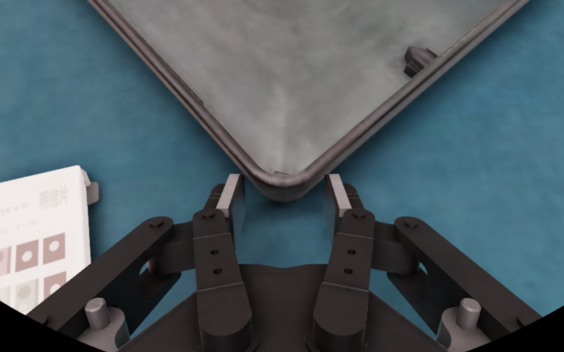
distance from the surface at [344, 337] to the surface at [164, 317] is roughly 4.7 cm
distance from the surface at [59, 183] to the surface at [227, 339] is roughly 15.9 cm
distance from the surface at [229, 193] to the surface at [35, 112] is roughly 16.2 cm
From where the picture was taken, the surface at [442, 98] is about 22.5 cm away.
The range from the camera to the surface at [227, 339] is 7.5 cm.
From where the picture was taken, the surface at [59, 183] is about 18.7 cm away.
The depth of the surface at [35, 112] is 22.4 cm.
